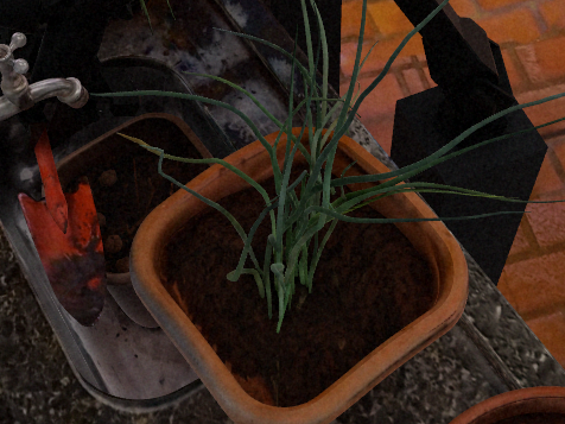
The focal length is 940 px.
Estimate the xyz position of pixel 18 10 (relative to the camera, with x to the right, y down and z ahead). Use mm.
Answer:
(-253, -193, 895)

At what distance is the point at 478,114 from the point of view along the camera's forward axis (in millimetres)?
1117

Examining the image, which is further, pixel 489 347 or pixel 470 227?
pixel 470 227

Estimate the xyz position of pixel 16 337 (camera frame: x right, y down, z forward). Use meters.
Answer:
(-0.301, 0.142, 1.055)

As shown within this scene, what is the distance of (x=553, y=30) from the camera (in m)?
2.362

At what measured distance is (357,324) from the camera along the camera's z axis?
33.52 inches

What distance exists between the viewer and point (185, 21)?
1.283m

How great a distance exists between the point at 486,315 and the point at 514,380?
0.078m

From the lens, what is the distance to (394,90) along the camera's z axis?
228.3 centimetres

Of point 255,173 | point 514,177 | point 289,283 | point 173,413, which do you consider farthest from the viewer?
point 514,177

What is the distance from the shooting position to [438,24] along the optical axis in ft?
3.229

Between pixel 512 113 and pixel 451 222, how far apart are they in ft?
0.528

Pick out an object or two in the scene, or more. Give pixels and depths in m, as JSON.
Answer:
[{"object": "orange trowel", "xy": [70, 223], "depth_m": 1.029}, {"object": "orange square pot", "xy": [262, 279], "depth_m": 0.852}, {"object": "metal tap", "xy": [65, 90], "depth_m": 0.858}, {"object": "tap cross handle", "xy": [4, 57], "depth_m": 0.787}]

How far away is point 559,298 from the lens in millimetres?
2014

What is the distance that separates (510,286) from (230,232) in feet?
4.227

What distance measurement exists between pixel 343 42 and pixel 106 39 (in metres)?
1.172

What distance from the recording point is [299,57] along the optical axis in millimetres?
1217

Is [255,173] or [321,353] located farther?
[255,173]
